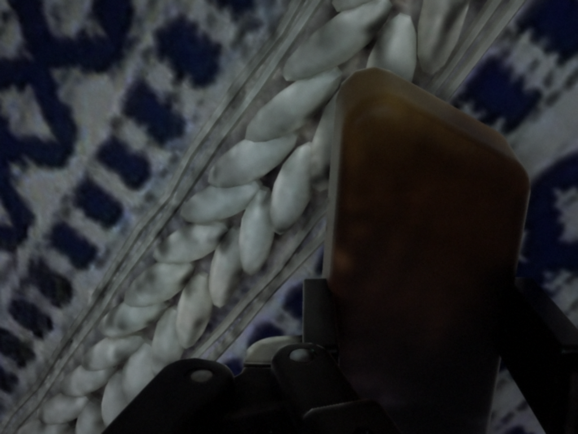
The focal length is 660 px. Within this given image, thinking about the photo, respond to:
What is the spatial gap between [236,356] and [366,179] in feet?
0.338

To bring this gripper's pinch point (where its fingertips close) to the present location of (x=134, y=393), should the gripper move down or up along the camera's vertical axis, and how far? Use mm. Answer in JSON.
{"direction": "down", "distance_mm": 37}

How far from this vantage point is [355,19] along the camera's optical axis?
147 mm

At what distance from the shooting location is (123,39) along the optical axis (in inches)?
7.02

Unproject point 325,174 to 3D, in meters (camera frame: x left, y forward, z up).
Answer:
(-0.009, 0.168, 0.011)

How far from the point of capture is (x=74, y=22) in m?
0.181

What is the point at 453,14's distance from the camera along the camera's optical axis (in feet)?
0.465

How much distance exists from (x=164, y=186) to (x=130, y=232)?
0.075 ft

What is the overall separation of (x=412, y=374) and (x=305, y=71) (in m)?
0.081

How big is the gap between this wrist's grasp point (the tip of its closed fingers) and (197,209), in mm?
66

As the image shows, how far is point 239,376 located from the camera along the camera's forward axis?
12.6 cm

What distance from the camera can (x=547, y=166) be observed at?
164 millimetres

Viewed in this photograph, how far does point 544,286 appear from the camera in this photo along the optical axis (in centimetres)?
18.3

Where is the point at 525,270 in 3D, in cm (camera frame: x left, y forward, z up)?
(-6.5, 18.1, -1.5)

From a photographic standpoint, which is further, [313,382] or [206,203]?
[206,203]

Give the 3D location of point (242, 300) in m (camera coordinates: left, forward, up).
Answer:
(0.014, 0.205, -0.026)

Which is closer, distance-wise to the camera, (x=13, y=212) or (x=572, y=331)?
(x=572, y=331)

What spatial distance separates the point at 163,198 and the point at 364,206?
0.078 m

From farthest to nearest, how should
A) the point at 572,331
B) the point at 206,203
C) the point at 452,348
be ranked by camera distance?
1. the point at 206,203
2. the point at 452,348
3. the point at 572,331

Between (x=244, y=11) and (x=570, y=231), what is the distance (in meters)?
0.101

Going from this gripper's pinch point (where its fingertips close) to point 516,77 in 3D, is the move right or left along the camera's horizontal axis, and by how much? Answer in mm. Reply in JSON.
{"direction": "right", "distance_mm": 21}

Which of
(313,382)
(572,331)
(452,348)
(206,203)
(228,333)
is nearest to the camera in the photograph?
(313,382)

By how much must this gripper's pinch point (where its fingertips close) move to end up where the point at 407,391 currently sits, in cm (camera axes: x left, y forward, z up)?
(0.1, 0.4, -2.2)

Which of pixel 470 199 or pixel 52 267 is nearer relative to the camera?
pixel 470 199

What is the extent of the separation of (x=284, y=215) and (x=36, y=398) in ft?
0.489

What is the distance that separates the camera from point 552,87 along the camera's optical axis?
0.508 ft

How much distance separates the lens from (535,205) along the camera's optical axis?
0.170 metres
